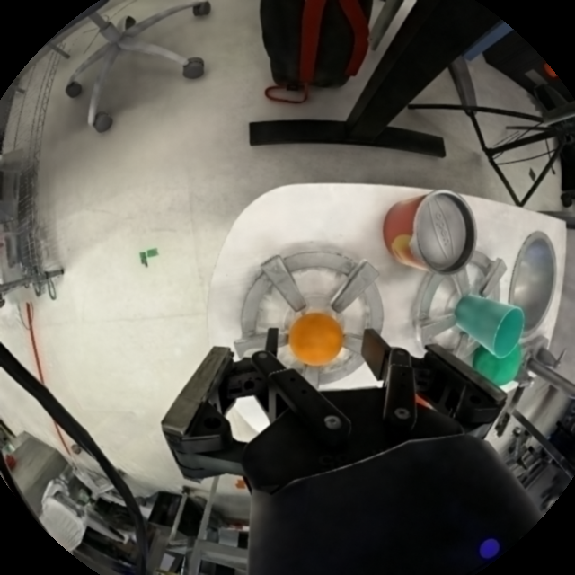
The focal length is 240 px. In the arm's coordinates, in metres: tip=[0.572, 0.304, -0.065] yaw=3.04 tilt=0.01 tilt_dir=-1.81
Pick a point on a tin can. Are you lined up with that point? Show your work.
Tin can: pixel (394, 235)
Spot straight below the gripper: (314, 321)
Gap right in the image: about 0.061 m
Gap up in the image: about 0.078 m
Image right, in the arm's axes = (cos(yaw), sin(yaw)) = (cos(3.04), sin(3.04)) = (-0.995, 0.101)
Image up, in the arm's axes = (-sin(yaw), cos(yaw)) = (-0.101, -0.995)
Move = gap right * image right + gap up * image up = 0.061 * (-0.995, 0.101) + 0.078 * (-0.101, -0.995) = (-0.069, -0.071) m
Target = tip + move = (0.572, 0.304) + (-0.069, -0.071) = (0.503, 0.233) m
Length of the move = sqrt((-0.069)^2 + (-0.071)^2) = 0.099 m
Lined up (within 0.02 m)? 0.099 >= 0.02, so no
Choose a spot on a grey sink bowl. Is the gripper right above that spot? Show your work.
Grey sink bowl: pixel (535, 306)
Spot straight below the gripper: (314, 321)
Gap right in the image: about 0.406 m
Gap up in the image: about 0.001 m
Image right, in the arm's axes = (cos(yaw), sin(yaw)) = (cos(3.04), sin(3.04)) = (-0.995, 0.101)
Image up, in the arm's axes = (-sin(yaw), cos(yaw)) = (-0.101, -0.995)
Move = gap right * image right + gap up * image up = 0.406 * (-0.995, 0.101) + 0.001 * (-0.101, -0.995) = (-0.404, 0.040) m
Target = tip + move = (0.572, 0.304) + (-0.404, 0.040) = (0.168, 0.344) m
Length of the move = sqrt((-0.404)^2 + 0.040^2) = 0.406 m
Lined up (within 0.02 m)? 0.406 >= 0.02, so no
